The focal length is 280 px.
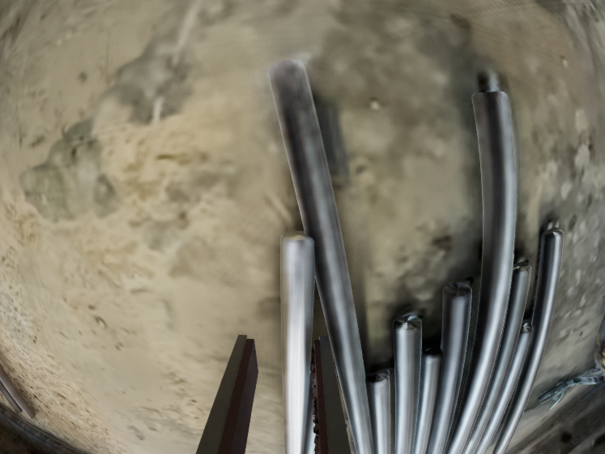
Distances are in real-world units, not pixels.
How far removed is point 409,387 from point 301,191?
101 millimetres

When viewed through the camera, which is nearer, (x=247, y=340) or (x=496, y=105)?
(x=496, y=105)

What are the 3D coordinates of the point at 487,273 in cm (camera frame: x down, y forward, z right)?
(1.7, 8.6, 6.7)

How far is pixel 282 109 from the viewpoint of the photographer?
0.267 feet

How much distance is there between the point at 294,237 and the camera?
93 millimetres

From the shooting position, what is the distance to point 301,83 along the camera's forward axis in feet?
0.258

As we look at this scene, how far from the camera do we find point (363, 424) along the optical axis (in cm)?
12.2

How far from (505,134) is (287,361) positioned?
11.5 cm

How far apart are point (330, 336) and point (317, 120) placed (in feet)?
0.263

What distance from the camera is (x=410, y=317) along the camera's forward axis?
0.108 meters

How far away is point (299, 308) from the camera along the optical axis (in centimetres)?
9.7

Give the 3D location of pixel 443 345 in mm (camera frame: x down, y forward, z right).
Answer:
(52, 107, 62)

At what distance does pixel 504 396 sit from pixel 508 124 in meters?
0.160

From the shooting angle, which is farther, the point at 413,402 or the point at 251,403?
the point at 413,402

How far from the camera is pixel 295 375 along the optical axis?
108mm

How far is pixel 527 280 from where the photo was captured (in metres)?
0.095

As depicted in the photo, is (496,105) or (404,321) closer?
(496,105)

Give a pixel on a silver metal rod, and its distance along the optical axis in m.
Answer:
(297, 384), 0.110 m
